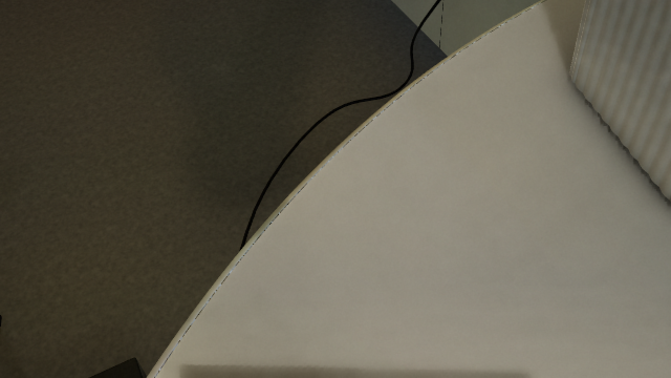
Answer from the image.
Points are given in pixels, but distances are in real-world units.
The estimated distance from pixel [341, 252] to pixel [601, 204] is 9.3 cm.
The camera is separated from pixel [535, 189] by 24.2 cm.
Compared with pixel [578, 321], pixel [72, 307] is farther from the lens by 129.8 cm.
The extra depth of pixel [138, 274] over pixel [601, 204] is 131.7 cm.
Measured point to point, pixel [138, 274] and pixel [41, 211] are 34.8 cm apart.
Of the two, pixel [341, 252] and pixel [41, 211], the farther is pixel [41, 211].
